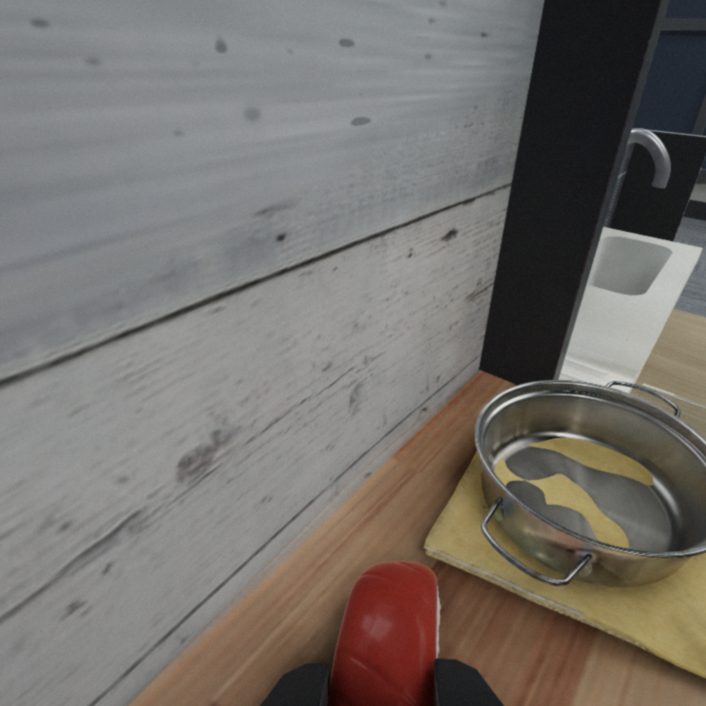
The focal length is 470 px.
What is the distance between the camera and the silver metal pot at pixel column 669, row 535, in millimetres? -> 185 millimetres
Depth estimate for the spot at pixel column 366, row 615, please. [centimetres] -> 14.0 centimetres
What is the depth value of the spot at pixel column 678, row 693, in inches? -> 5.8 inches
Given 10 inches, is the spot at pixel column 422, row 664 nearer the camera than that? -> yep
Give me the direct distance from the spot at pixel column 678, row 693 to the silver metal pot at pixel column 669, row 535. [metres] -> 0.058 metres
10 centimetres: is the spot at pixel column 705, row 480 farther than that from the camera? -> yep
